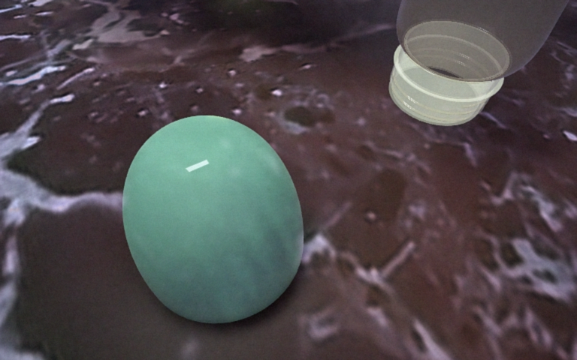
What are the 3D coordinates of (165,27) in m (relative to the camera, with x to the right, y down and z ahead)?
(-0.078, -0.097, 0.211)

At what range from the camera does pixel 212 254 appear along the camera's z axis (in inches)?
3.27

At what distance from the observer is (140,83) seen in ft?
0.589

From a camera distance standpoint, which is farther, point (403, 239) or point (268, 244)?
point (403, 239)

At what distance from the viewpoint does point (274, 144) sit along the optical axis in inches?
6.16

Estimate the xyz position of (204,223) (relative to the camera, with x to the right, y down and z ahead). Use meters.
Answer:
(-0.020, 0.010, 0.079)

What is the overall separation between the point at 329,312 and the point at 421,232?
0.161ft

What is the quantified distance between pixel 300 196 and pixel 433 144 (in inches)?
2.79

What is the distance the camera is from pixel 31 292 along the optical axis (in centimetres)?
11.5

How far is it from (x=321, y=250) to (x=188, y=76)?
12.3 cm

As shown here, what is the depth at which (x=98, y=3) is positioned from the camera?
0.741ft

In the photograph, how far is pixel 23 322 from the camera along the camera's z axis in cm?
11.0

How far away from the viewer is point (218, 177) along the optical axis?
79mm

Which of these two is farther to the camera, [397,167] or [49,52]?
[49,52]

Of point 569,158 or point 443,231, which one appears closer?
point 443,231

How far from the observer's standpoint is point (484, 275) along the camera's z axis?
122 millimetres

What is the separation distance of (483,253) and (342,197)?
0.187ft
